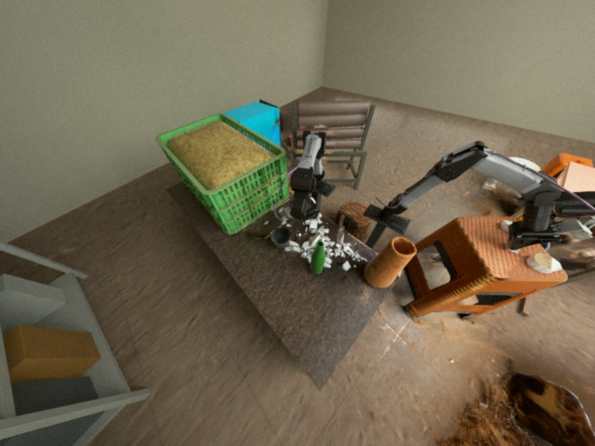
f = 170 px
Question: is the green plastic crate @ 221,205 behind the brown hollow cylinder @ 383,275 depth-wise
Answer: Yes.

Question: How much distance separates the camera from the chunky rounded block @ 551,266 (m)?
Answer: 0.618

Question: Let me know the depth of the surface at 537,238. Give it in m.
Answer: 0.605

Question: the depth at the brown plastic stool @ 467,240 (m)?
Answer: 0.730

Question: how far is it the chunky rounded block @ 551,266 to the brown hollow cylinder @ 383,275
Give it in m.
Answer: 0.577

